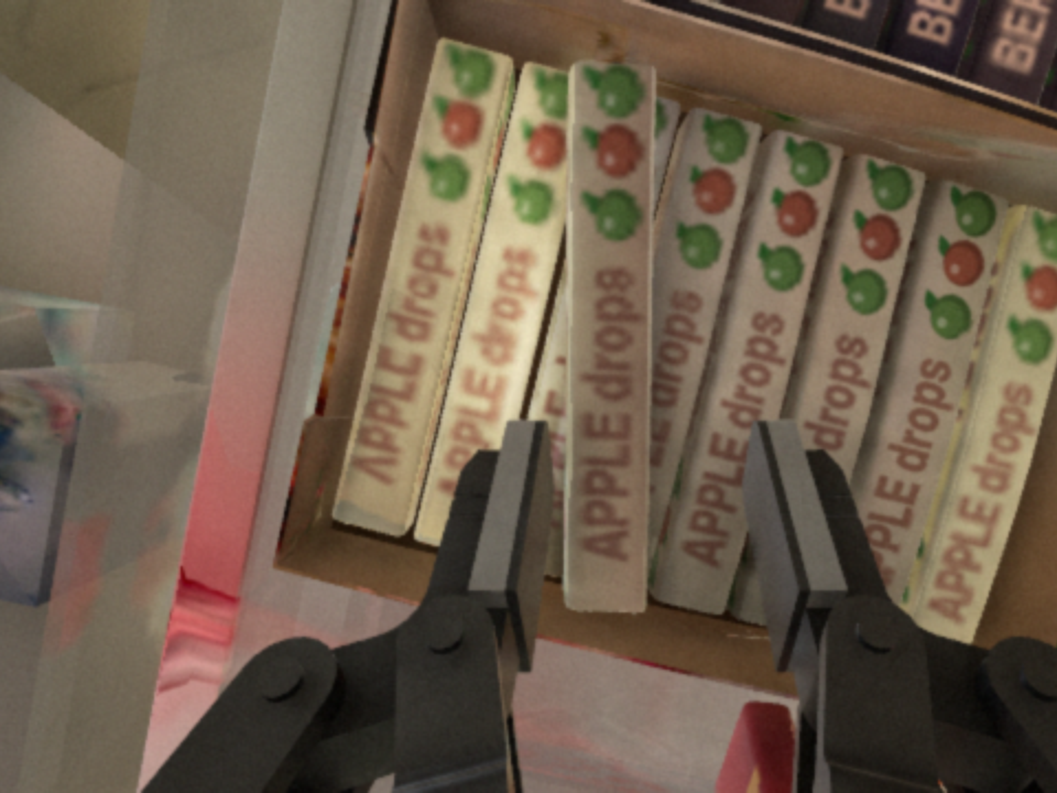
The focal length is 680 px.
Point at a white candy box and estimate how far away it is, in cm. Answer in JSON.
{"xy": [615, 241], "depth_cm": 12.7}
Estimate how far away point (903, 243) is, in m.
0.144
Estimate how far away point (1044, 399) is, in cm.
14.7
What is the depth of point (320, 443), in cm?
13.7
